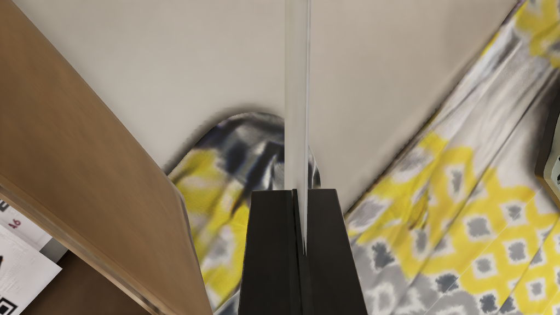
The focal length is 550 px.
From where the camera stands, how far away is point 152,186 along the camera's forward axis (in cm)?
32.9

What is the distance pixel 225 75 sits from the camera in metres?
0.414

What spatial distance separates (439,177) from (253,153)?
0.797 ft

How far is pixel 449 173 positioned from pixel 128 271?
1.414 feet

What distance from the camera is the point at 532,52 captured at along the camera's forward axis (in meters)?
0.593

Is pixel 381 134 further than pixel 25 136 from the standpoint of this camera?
Yes

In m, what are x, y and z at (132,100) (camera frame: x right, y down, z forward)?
(-0.103, -0.040, 0.382)

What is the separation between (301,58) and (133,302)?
28.5cm

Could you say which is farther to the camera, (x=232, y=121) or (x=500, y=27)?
(x=500, y=27)

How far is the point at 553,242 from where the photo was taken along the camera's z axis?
736 mm

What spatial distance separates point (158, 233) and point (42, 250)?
4.70 inches

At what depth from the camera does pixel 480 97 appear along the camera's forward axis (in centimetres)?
56.4

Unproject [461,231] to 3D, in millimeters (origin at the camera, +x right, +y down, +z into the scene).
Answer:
(206, 84, 620)

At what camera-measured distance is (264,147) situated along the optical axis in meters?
0.420

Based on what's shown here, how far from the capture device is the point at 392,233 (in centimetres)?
55.9

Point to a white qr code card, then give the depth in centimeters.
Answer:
(295, 171), 8.4 centimeters

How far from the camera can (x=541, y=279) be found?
748 millimetres

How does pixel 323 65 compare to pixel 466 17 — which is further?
pixel 466 17
